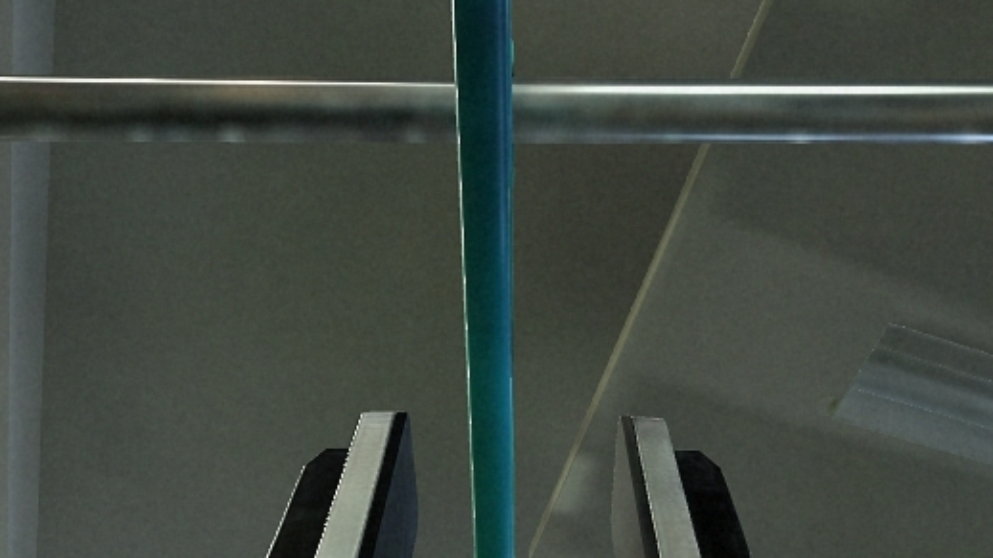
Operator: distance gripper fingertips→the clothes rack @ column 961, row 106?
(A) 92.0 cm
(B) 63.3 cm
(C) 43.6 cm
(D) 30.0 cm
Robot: (D)
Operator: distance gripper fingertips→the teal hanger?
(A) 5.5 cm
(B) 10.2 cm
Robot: (A)
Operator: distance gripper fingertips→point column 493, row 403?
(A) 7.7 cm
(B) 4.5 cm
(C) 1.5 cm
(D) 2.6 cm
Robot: (B)
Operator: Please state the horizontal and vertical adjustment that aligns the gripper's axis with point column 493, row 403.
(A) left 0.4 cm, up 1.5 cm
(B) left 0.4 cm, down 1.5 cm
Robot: (B)
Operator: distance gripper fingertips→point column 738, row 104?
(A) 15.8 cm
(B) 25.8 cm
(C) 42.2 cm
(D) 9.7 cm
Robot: (B)
